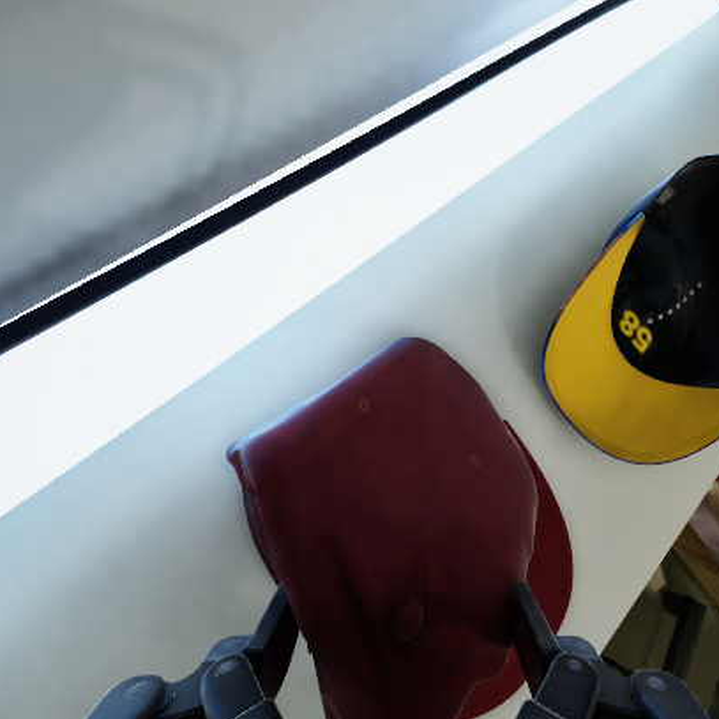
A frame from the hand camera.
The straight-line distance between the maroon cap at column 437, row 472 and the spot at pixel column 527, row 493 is 2.7 inches.
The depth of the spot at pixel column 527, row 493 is 6.6 inches.
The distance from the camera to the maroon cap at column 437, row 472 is 5.5 inches.
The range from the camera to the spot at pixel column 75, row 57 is 3.4 inches.
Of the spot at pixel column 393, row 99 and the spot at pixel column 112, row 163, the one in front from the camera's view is the spot at pixel column 112, row 163.
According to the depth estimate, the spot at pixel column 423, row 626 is 4.6 inches from the camera.
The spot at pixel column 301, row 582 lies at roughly 4.4 inches from the camera.
